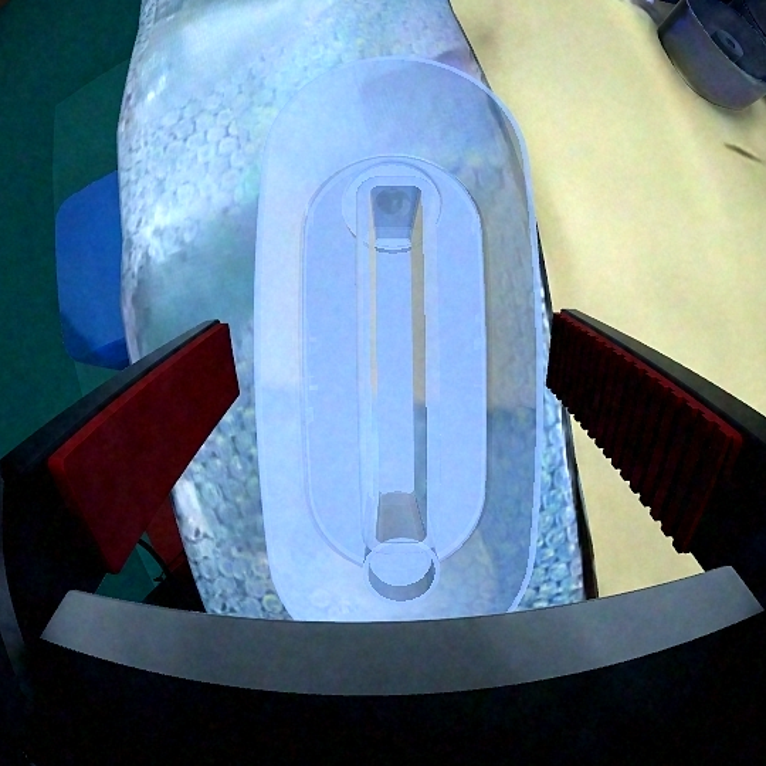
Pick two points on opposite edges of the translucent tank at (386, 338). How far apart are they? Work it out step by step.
Actual size: about 6.6 cm
Edges: (254, 338), (543, 338)
Size in the image = 543 - 254 = 289 px
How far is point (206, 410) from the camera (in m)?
0.09
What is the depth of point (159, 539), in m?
0.90
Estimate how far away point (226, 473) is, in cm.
18.8
